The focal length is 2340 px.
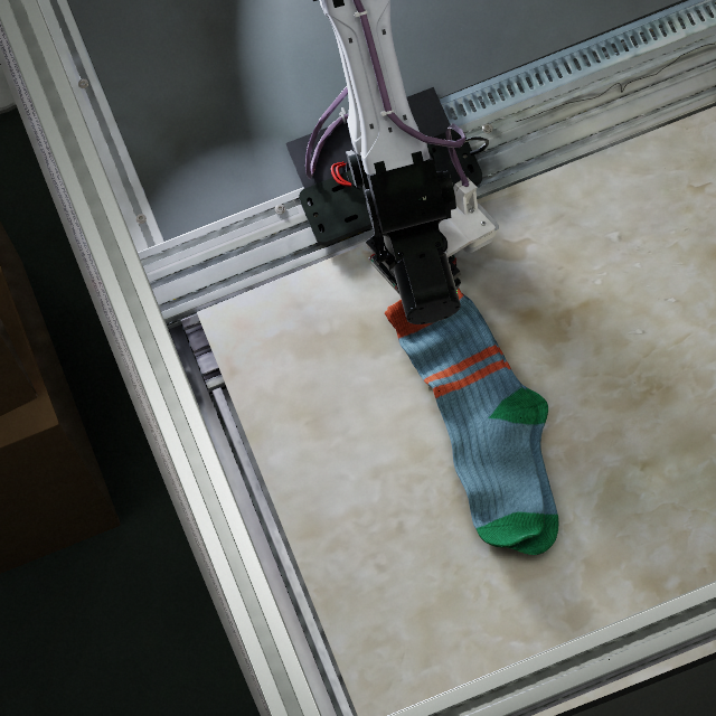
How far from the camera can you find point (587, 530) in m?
2.480

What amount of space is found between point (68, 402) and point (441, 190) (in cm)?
108.9

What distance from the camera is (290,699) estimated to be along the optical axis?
1503mm

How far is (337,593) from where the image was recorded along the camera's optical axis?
2.477 m

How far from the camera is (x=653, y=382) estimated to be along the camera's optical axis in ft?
8.307

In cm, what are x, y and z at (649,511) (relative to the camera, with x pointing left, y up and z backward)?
(-30.9, -16.3, -248.2)

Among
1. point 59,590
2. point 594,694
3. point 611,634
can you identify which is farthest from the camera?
point 59,590

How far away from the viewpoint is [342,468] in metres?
2.525

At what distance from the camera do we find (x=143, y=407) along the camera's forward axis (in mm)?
1636

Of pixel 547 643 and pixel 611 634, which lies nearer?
pixel 611 634

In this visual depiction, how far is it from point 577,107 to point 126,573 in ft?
3.467

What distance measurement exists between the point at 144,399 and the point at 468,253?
0.913 metres

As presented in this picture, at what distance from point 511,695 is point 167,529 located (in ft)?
6.158

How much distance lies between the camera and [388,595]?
2471mm

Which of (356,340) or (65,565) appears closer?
(356,340)

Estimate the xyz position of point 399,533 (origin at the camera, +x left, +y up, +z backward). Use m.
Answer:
(-0.045, -0.186, -2.494)

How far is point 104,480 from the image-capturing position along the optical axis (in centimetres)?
336.6
